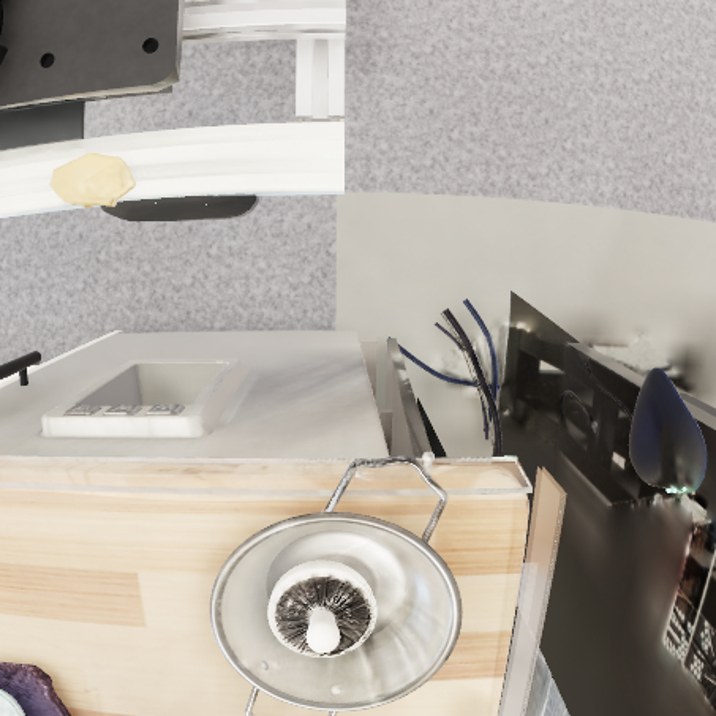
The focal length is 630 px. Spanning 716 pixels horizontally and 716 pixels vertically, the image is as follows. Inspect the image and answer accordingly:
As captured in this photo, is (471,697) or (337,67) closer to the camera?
(337,67)

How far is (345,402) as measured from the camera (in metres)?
0.46

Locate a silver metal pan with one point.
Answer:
(242, 618)

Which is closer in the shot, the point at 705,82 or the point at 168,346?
the point at 168,346

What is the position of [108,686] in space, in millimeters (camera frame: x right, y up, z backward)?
(-128, -166, -273)

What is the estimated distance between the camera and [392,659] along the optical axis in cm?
25.7

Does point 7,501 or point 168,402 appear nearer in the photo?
point 7,501

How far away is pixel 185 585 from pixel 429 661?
0.372ft

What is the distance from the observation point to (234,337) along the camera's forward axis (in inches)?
29.94

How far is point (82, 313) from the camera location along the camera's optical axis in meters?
0.83

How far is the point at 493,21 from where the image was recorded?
77.5 cm

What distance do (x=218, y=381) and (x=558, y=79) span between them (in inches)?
25.51

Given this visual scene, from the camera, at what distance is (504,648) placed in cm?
27.4

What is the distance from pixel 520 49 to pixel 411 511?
748 millimetres

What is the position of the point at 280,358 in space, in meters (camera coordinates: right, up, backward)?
(-0.077, 0.000, -0.626)

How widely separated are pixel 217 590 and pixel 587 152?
2.591 ft

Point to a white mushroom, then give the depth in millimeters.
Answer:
[309,604], 237 millimeters

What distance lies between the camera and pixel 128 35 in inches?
7.62

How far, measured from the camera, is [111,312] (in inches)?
32.79
